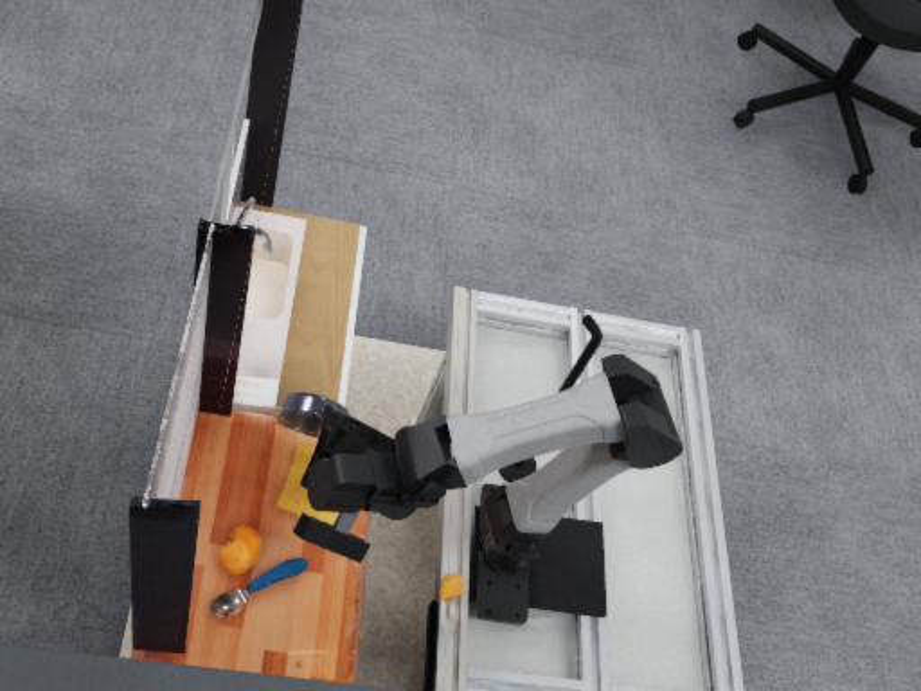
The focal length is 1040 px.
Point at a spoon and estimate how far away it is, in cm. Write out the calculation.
Position in the image: (223, 607)
Edges: (210, 612), (307, 562)
Span in pixels = √((307 − 210)² + (612 − 562)²) = 109 px
True span ≈ 13.8 cm
Depth = focal length × true span ÷ span in pixels = 1040 × 13.8 ÷ 109 = 131.7 cm
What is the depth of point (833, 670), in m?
2.08
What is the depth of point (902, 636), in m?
2.16
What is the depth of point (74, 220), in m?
2.23
